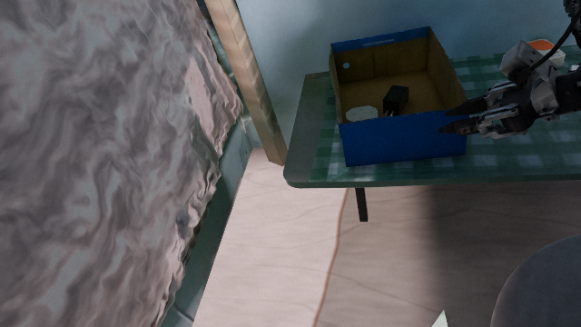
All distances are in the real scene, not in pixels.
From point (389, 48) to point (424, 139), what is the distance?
0.31 meters

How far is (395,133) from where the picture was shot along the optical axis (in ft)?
2.28

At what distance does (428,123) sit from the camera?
0.68 meters

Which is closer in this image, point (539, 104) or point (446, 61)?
point (539, 104)

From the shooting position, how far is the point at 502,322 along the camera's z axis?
0.54 m

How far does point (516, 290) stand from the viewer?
0.56 m

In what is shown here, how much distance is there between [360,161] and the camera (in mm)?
752

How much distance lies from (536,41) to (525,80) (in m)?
0.55

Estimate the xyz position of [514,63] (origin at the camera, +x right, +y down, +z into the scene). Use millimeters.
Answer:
(273, -122, 462)

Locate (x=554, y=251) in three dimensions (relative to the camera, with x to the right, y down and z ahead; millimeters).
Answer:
(399, 133, 573)

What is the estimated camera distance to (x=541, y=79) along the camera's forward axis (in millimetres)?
470

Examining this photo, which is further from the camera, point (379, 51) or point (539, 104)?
point (379, 51)

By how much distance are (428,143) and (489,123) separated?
0.20 metres

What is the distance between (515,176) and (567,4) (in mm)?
295

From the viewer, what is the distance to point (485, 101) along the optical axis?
22.11 inches

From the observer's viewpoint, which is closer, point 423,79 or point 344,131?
point 344,131

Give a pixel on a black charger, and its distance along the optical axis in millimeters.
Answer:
[399, 98], 820 millimeters

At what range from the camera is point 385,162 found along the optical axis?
0.75 m
